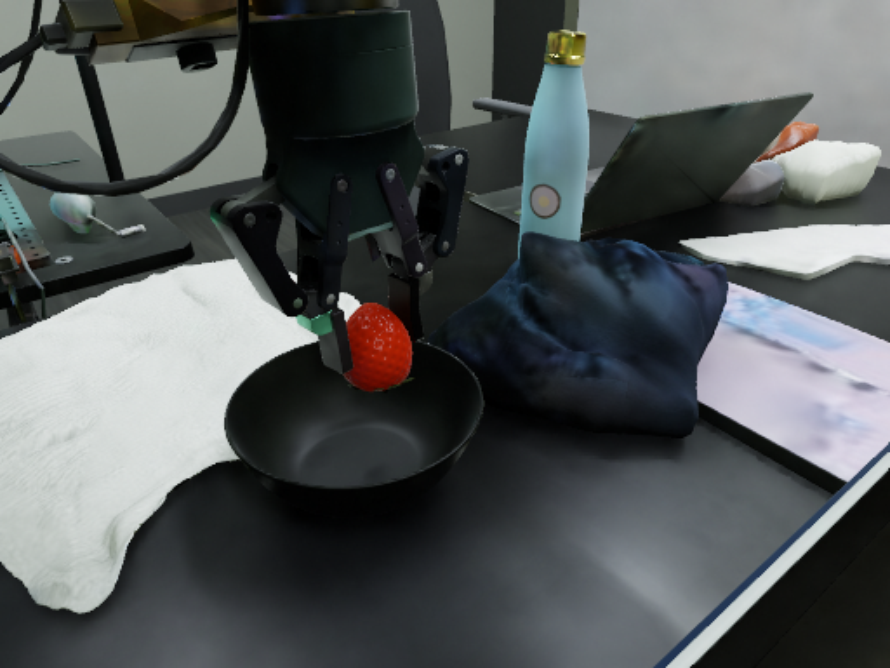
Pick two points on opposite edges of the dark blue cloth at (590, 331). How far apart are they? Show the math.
Physical span ≈ 18.8 cm
Endpoints: (472, 302), (701, 358)
Span in the image = √((701 − 472)² + (358 − 302)²) = 236 px
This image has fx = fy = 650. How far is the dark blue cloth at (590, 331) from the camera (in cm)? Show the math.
Distance = focal length × physical span / span in the image = 650 × 18.8 / 236 = 51.8 cm
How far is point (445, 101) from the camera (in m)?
1.985
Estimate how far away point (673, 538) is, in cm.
41.0
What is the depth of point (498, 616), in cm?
36.3
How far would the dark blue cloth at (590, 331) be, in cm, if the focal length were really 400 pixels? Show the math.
Distance = focal length × physical span / span in the image = 400 × 18.8 / 236 = 31.9 cm
